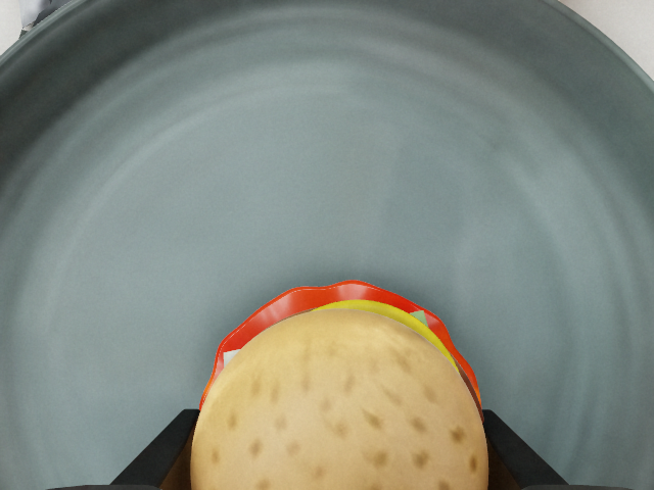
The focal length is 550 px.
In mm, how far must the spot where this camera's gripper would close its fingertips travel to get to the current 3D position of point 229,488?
35

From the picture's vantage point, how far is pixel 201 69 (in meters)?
0.182

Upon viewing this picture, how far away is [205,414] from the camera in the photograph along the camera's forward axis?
4.66 inches

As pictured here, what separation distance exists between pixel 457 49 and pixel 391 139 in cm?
3.6

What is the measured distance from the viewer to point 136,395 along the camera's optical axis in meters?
0.179

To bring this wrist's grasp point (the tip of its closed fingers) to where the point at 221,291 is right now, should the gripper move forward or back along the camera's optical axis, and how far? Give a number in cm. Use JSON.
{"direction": "forward", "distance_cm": 4.3}

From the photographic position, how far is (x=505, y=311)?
0.181 meters

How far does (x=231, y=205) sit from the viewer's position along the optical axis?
0.182m

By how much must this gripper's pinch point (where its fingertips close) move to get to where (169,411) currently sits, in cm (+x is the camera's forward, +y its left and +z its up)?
(4.1, 5.2, -0.9)

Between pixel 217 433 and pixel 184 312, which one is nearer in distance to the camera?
pixel 217 433

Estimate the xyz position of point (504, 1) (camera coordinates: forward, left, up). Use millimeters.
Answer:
(158, -51, 71)

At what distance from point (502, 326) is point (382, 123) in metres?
0.079

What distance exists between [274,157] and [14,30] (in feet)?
0.336

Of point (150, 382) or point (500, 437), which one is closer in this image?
point (500, 437)

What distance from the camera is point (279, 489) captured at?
0.107 meters

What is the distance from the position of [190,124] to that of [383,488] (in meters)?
0.130

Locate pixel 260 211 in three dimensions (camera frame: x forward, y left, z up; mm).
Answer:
(182, 22, 11)

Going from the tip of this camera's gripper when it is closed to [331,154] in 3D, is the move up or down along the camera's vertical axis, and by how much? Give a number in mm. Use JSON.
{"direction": "up", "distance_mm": 76}

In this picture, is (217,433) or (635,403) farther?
(635,403)

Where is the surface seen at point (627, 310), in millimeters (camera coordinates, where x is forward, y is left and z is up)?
(179, -99, -22)

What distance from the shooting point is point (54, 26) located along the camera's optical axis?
15.4 centimetres

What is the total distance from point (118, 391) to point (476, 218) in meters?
0.131

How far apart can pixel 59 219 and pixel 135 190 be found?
1.04 inches

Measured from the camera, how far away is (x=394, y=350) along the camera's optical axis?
114mm

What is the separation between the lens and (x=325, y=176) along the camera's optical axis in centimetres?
18.3
